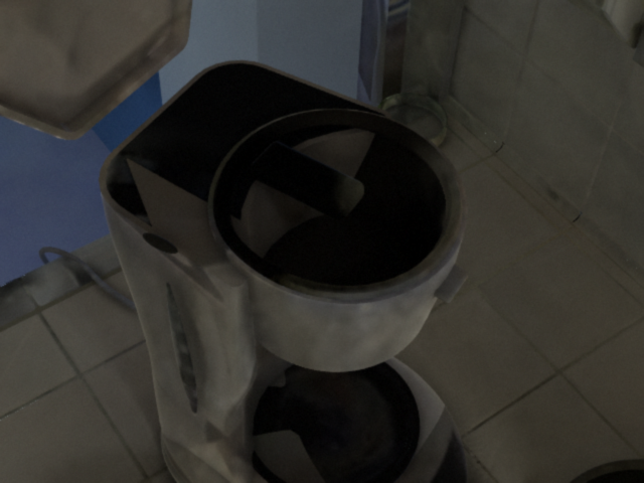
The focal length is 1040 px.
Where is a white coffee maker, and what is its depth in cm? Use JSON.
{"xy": [334, 264], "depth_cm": 66.4}
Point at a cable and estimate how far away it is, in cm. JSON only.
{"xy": [44, 251], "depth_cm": 93.1}
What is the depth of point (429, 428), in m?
0.789
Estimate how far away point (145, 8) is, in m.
0.656
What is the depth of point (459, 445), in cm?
80.1
